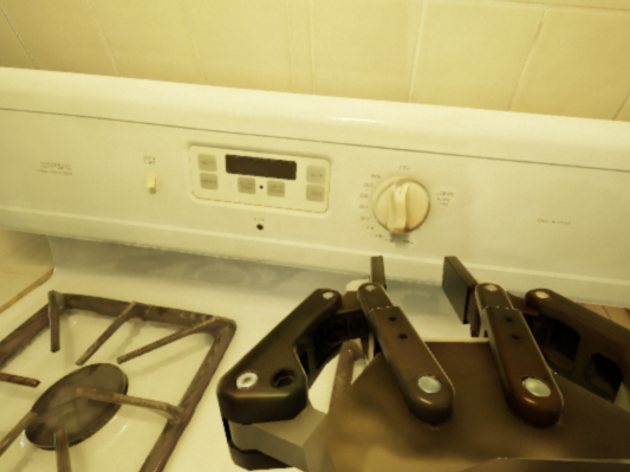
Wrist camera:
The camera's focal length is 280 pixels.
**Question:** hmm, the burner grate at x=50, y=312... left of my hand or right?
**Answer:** Left.

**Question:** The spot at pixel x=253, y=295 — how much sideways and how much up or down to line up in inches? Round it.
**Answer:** 7 inches to the left, 5 inches down.

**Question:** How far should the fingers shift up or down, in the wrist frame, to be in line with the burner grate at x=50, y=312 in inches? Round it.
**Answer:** 5 inches down.

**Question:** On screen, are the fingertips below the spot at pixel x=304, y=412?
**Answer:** No.

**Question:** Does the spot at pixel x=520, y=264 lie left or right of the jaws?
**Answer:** Right.

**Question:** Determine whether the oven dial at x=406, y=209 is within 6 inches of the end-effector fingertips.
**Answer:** Yes.

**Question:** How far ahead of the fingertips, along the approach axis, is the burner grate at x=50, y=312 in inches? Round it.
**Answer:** Roughly 5 inches.

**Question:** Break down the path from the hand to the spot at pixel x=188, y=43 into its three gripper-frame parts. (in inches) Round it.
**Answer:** 9 inches to the left, 7 inches up, 8 inches forward.

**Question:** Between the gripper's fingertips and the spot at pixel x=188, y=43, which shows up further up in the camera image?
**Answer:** The spot at pixel x=188, y=43.

